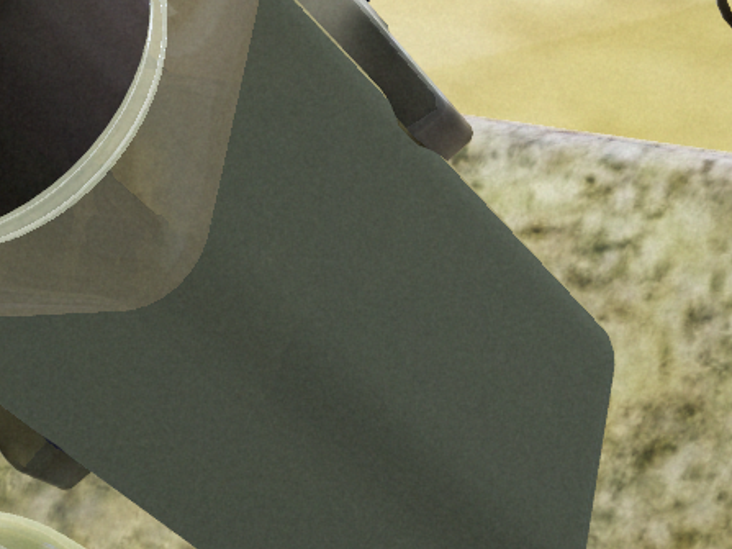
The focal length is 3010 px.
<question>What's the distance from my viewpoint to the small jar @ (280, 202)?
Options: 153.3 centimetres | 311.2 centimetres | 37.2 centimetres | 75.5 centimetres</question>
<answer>37.2 centimetres</answer>
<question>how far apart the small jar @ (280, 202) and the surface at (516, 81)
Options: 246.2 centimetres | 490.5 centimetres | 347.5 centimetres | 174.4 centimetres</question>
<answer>174.4 centimetres</answer>
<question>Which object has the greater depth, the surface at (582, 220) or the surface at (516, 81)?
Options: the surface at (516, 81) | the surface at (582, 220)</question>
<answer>the surface at (516, 81)</answer>
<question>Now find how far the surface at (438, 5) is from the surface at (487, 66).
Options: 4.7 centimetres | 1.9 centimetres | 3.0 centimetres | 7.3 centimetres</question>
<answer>7.3 centimetres</answer>
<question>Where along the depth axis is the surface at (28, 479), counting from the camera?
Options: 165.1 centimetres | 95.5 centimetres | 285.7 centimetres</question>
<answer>95.5 centimetres</answer>
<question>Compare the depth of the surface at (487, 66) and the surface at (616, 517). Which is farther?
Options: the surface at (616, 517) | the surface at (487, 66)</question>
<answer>the surface at (487, 66)</answer>
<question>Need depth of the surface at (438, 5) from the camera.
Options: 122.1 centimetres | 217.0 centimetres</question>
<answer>217.0 centimetres</answer>
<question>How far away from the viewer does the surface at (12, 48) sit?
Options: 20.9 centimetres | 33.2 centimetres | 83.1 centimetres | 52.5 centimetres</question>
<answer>33.2 centimetres</answer>
